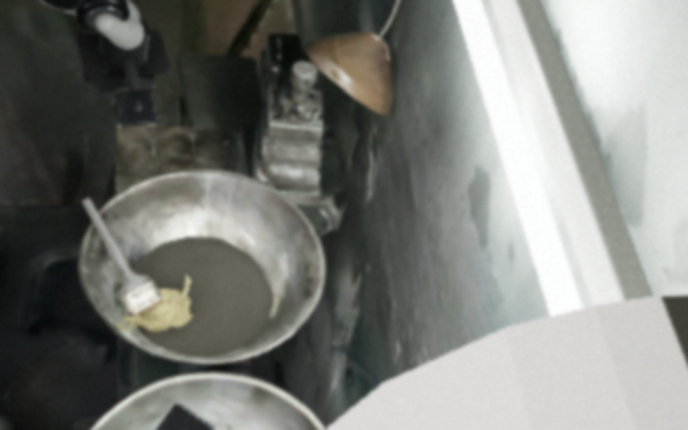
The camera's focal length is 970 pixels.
i need the depth for pixel <326, 317>
(Unit: meters) Round it. Reply in plain English.

From the viewpoint of this photo, pixel <326, 317> is 1.9 m away.

Give me the depth of pixel <359, 162>. (Unit: meters) Round it. Reply in plain English.

Looking through the camera, pixel <359, 162> is about 1.6 m away.

Give me the depth of the yellow bristled brush located at <140, 303>. (Unit: meters) Round it. Reply in plain English.

From the lens, the yellow bristled brush located at <140, 303> is about 1.3 m away.

Can you tell how far the metal basin located at <222, 251> is from the camera, in meters? Round it. Reply in plain English.

The camera is separated from the metal basin located at <222, 251> by 1.4 m.

quick q: the brown lamp shade located at <344, 62> under 3 m from the cam?

Yes.

Tell me: pixel <250, 144> or pixel <567, 60>, which is nearer the camera? Reply in plain English.

Depth-wise, of pixel <250, 144> and pixel <567, 60>, the nearer is pixel <567, 60>.

How far back from the lens is pixel <138, 30>, in meters? Round it. Reply in plain English.

The camera is separated from pixel <138, 30> by 1.2 m.

